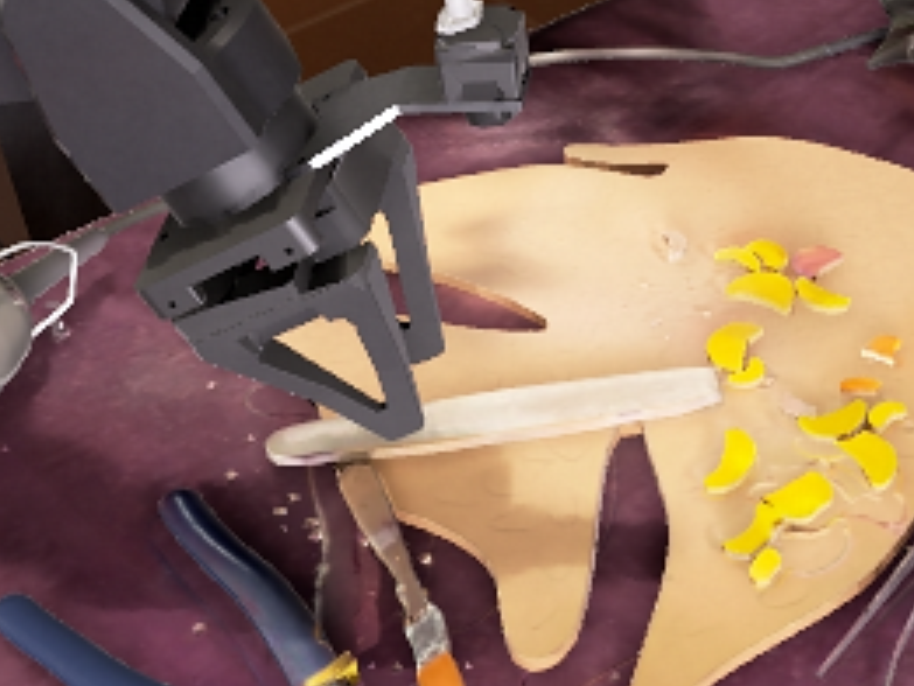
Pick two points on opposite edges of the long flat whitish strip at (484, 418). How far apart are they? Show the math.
Physical size ≈ 17.8 cm
Endpoints: (266, 449), (717, 386)
Size in pixels = √((717 − 266)² + (449 − 386)²) = 455 px
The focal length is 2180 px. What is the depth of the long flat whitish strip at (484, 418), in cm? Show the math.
Distance = focal length × physical size / size in pixels = 2180 × 17.8 / 455 = 85.3 cm
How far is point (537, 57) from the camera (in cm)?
104.6
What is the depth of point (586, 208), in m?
0.957
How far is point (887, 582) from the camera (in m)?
0.788
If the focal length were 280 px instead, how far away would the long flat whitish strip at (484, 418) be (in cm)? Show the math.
Distance = focal length × physical size / size in pixels = 280 × 17.8 / 455 = 11.0 cm
